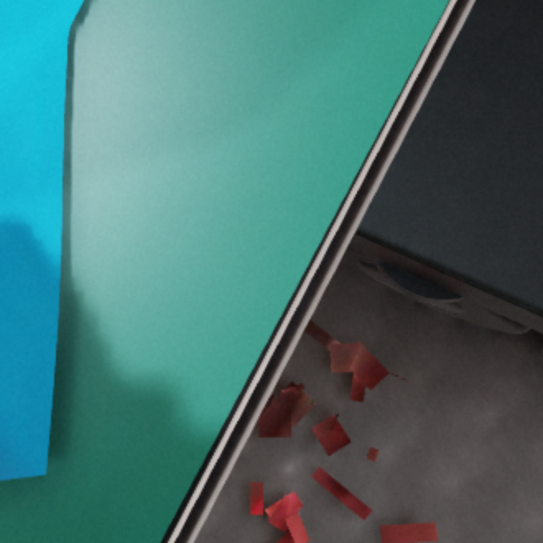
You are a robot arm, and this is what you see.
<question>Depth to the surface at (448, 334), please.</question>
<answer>956mm</answer>
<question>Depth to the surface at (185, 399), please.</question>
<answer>221mm</answer>
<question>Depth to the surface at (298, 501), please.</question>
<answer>944mm</answer>
